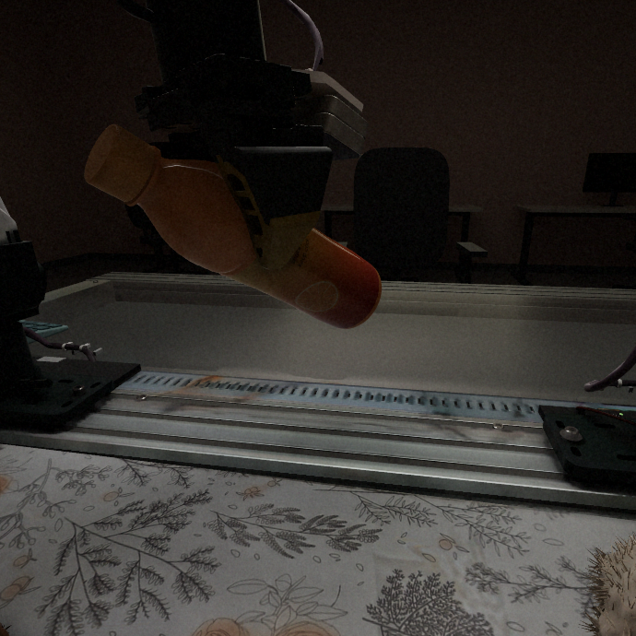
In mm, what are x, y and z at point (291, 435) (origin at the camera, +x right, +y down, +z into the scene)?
(-21, 101, 348)

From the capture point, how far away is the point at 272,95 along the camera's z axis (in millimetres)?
196

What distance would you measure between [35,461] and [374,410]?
279 millimetres

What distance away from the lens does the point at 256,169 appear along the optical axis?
193 mm

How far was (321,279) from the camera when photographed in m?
0.274

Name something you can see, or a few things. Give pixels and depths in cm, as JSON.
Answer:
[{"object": "orange juice bottle", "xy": [347, 296], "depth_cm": 29.4}]

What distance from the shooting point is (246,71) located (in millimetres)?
185

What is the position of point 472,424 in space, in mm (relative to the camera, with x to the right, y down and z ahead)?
(142, 97, 353)

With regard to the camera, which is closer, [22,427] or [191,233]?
[191,233]

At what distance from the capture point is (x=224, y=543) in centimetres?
24.5

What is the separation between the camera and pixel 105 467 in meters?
0.318

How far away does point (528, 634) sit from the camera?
0.598 ft

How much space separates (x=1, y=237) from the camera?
362mm

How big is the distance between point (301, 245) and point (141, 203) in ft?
0.300

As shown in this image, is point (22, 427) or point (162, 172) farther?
point (22, 427)

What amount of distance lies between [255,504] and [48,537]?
4.87 inches

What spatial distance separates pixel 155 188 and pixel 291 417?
238 millimetres

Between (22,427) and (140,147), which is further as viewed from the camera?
(22,427)
